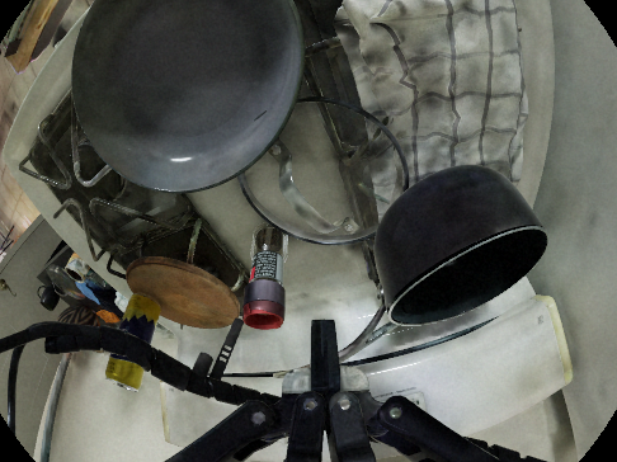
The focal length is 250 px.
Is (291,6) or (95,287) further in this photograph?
(95,287)

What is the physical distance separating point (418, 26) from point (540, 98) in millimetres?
205

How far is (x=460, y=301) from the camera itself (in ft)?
0.812

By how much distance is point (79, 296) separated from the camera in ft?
2.298

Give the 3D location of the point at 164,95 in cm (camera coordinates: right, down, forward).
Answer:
(-12.9, -12.1, 17.2)

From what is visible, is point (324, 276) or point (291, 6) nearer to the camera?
point (291, 6)

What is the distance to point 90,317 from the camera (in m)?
0.755

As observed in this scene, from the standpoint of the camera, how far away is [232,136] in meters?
0.198

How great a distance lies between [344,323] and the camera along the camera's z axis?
1.363 ft

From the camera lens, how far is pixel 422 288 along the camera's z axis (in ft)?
0.888

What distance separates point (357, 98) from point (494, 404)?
43.4cm

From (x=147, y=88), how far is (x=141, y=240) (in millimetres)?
217

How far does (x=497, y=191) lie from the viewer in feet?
0.474

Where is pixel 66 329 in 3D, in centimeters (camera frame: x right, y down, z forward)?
(-9.9, 4.1, 6.0)

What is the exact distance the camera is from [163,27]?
5.20 inches

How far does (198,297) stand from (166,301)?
0.067 m

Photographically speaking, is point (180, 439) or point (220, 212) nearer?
point (220, 212)
